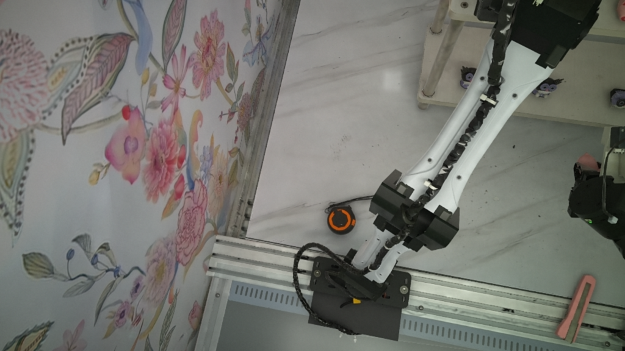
Ranking the pink box cutter at <573, 326> and pixel <276, 12> by depth, the farther comes out as pixel <276, 12>.
Seen from the camera, pixel <104, 120> lies at a depth of 471 millimetres.
Pixel <380, 125> is farther from the camera than pixel <69, 86> by 555 millimetres.
In the comparison between pixel <149, 270> and pixel <319, 142>, the closer to the camera is pixel <149, 270>.
From the lens, pixel <303, 101> is about 994 millimetres away.
